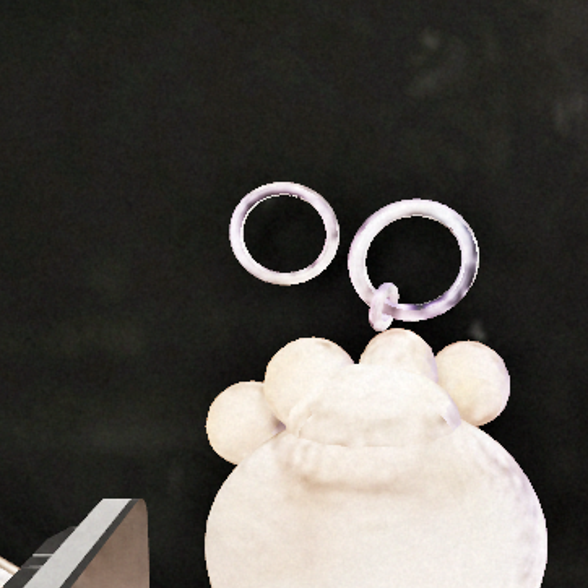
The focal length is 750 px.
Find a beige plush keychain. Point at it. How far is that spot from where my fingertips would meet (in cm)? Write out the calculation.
Where the fingertips would meet: pixel (377, 533), depth ≈ 14.5 cm
Beige plush keychain: pixel (393, 478), depth ≈ 13.7 cm
Ahead = object depth - fingertip depth = 13.7 - 14.5 = -0.8 cm
Right of the fingertips ≈ 0.3 cm
Down from the fingertips ≈ -1.3 cm
Straight-line distance = sqrt(ahead^2 + right^2 + down^2) = sqrt((-0.8)^2 + 0.3^2 + (-1.3)^2) = 1.6 cm
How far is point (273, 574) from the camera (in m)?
0.138
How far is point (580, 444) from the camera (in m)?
0.177
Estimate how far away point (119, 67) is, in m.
0.172
